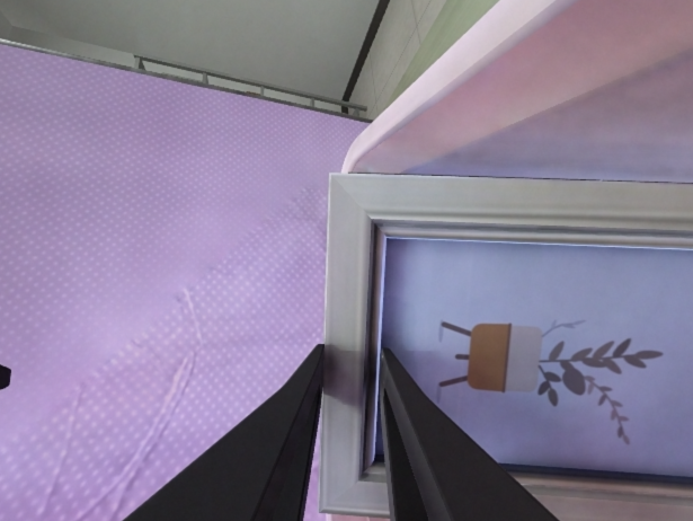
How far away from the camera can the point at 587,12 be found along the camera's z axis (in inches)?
2.12

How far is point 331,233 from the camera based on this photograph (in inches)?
3.82

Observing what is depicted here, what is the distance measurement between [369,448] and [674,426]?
127mm

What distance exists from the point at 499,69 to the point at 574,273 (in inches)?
3.24

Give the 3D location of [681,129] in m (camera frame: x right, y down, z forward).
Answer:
(0.110, -0.043, 0.083)

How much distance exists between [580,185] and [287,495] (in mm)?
142

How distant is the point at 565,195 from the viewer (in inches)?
3.69

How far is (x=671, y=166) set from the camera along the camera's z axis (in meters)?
0.115

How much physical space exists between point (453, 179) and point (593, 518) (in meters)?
0.149

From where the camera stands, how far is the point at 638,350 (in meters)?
0.104

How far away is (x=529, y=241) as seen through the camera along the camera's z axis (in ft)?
0.324

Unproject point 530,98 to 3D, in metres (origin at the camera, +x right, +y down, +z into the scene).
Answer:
(0.058, -0.050, 0.079)

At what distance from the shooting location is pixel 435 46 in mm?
354

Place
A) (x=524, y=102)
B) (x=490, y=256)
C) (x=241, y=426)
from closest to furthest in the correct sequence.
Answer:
(x=241, y=426)
(x=524, y=102)
(x=490, y=256)

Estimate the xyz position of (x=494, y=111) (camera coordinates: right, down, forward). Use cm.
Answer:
(5.2, -5.2, 8.8)

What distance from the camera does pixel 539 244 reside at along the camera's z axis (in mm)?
101

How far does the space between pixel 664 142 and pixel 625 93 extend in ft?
0.160

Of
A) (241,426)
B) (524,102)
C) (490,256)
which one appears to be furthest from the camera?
(490,256)

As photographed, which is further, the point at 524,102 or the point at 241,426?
the point at 524,102

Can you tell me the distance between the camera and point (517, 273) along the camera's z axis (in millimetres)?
103

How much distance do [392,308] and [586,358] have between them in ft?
0.270

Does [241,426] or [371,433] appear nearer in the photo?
[241,426]
